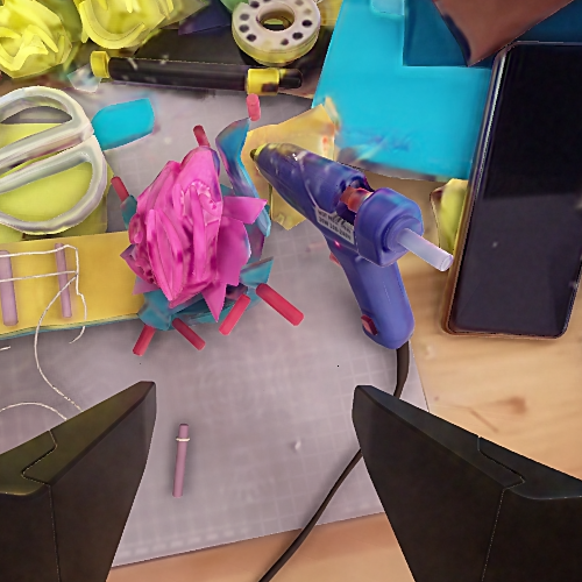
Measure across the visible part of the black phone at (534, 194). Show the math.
Actual size: about 16.5 cm
Opposite edges: (504, 337), (568, 41)
Size in pixels = sqrt((568 - 504)^2 + (337 - 41)^2) = 303 px
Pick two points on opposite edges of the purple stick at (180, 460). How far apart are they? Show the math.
Actual size: about 4.1 cm
Opposite edges: (178, 498), (183, 423)
Size in pixels = sqrt((183 - 178)^2 + (498 - 423)^2) = 75 px
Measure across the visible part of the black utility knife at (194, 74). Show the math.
Actual size: about 13.5 cm
Opposite edges: (90, 65), (301, 84)
Size in pixels = sqrt((301 - 90)^2 + (84 - 65)^2) = 212 px
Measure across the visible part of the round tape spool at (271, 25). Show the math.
Actual size: about 5.4 cm
Opposite edges: (231, 24), (319, 27)
Size in pixels = sqrt((319 - 231)^2 + (27 - 24)^2) = 88 px
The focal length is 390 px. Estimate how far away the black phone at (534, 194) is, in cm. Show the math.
Depth = focal length * actual size / size in pixels = 390 * 16.5 / 303 = 21.2 cm
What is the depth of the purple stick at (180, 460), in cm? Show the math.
Depth = focal length * actual size / size in pixels = 390 * 4.1 / 75 = 21.3 cm
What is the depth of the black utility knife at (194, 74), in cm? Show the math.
Depth = focal length * actual size / size in pixels = 390 * 13.5 / 212 = 24.8 cm
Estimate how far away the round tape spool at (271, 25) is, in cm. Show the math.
Depth = focal length * actual size / size in pixels = 390 * 5.4 / 88 = 23.9 cm
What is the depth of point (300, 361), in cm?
23.9
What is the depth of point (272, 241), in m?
0.249
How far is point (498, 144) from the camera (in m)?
0.220
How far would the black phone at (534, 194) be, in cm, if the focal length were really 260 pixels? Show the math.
Depth = focal length * actual size / size in pixels = 260 * 16.5 / 303 = 14.2 cm
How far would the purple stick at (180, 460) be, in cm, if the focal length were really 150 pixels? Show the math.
Depth = focal length * actual size / size in pixels = 150 * 4.1 / 75 = 8.2 cm
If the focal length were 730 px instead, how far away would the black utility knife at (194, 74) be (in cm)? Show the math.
Depth = focal length * actual size / size in pixels = 730 * 13.5 / 212 = 46.5 cm
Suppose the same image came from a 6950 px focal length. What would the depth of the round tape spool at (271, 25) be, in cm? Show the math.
Depth = focal length * actual size / size in pixels = 6950 * 5.4 / 88 = 426.5 cm
